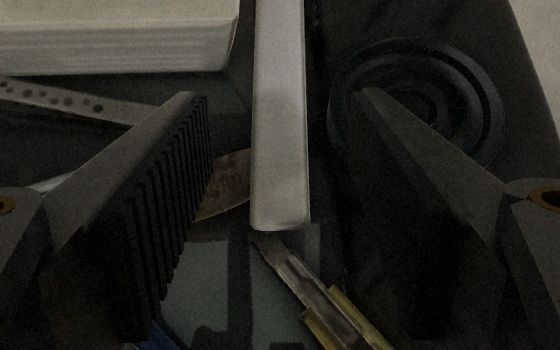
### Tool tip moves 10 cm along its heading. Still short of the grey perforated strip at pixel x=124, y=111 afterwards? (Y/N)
N

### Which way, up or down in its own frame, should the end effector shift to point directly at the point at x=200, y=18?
up

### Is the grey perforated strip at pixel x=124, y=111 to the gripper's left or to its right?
left

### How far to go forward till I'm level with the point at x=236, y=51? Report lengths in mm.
about 83 mm

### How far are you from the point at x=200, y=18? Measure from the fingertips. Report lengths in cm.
about 6.5 cm

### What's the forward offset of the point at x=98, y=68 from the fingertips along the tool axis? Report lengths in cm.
about 7.0 cm

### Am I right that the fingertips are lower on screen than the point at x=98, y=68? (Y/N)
Y

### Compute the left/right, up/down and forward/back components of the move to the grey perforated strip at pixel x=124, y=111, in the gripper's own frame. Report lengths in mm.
left: 60 mm / down: 10 mm / forward: 56 mm

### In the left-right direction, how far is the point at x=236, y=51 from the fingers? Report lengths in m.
left: 0.019 m

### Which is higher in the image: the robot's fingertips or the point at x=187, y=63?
the point at x=187, y=63

